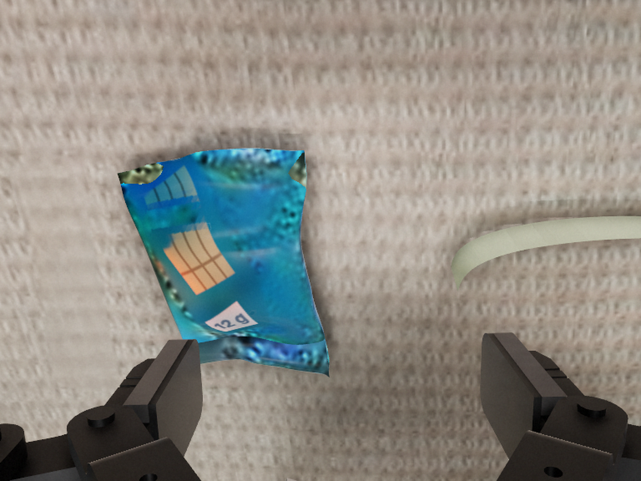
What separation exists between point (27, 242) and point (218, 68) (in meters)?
0.10

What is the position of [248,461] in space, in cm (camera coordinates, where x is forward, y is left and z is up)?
(25.9, 3.3, -10.0)

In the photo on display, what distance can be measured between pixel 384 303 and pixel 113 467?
6.04 inches

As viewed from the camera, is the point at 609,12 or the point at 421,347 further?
the point at 421,347

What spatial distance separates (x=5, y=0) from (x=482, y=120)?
0.536ft

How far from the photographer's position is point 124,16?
18.8cm

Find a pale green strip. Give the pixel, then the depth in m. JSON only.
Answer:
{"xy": [499, 240], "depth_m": 0.204}

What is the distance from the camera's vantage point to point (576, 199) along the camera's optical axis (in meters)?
0.21

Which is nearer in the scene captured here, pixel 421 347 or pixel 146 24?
pixel 146 24

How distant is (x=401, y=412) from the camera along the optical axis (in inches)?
9.69

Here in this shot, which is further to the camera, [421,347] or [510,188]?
[421,347]

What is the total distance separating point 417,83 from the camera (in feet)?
0.64

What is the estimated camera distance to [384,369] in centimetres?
23.8

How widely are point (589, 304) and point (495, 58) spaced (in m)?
0.10

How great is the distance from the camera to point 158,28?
189mm

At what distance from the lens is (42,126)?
202 millimetres

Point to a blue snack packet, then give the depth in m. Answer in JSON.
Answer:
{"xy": [229, 292], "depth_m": 0.203}

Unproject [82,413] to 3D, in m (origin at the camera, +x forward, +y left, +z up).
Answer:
(0.109, 0.045, -0.033)

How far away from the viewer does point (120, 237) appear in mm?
218
